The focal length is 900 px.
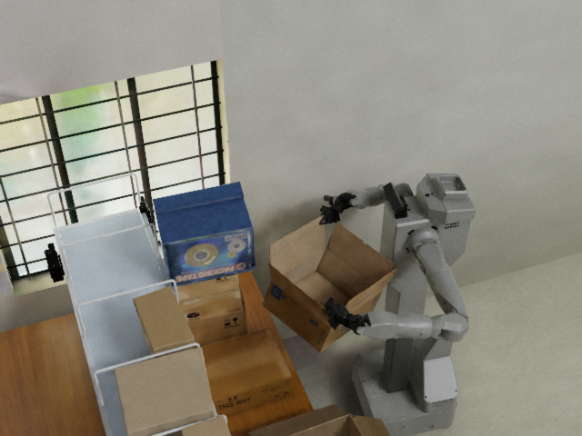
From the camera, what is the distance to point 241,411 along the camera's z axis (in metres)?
4.391

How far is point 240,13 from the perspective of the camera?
4.056 m

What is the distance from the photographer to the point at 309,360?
5.703 m

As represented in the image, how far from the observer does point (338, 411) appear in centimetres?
415.8

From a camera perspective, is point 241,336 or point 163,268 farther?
point 241,336

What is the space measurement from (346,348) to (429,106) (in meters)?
1.736

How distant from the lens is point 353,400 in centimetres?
548.9

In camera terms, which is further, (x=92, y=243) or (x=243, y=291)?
(x=243, y=291)

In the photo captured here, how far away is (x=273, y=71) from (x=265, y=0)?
394mm

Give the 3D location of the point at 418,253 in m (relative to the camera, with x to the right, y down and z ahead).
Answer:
(0.593, 0.167, 4.192)

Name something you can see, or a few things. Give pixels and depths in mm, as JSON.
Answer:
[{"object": "open brown carton", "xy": [359, 276], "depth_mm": 4493}, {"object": "blue printed box", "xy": [202, 245], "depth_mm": 3953}, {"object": "light brown box", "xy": [222, 302], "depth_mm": 4323}]

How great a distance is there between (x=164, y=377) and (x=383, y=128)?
202.8 centimetres

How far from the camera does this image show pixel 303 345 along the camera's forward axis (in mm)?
5785

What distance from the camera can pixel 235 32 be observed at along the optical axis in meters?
4.114

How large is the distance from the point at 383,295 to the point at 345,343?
15.91 inches

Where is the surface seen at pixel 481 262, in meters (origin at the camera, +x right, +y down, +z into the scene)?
(1.271, 0.300, 6.027)

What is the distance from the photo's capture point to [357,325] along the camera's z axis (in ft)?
12.436
